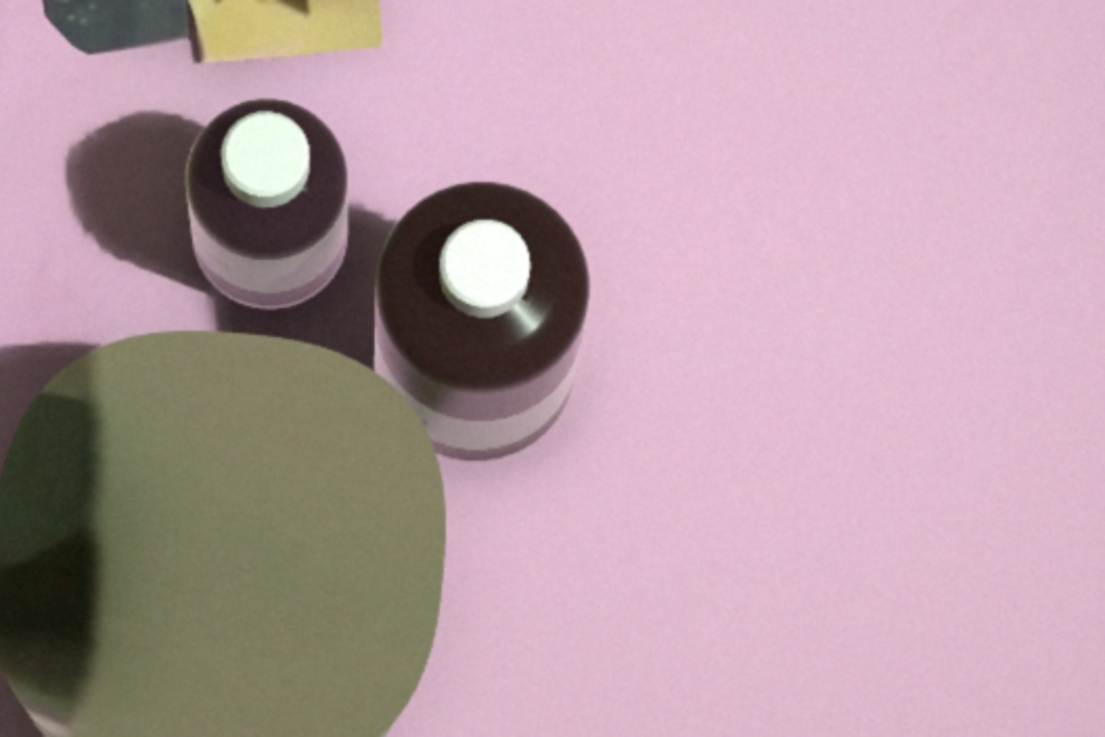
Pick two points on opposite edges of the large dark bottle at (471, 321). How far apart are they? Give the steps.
Real size ≈ 4.5 cm
Opposite edges: (374, 321), (585, 321)
Size in the image = 585 - 374 = 211 px
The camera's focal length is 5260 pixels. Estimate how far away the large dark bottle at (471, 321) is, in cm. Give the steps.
Distance from the camera = focal length * real size / size in the image = 5260 * 4.5 / 211 = 112.2 cm
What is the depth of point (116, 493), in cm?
112.8
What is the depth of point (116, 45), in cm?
121.6
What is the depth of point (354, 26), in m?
1.22
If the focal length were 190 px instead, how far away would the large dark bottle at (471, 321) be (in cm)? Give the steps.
Distance from the camera = focal length * real size / size in the image = 190 * 4.5 / 211 = 4.1 cm
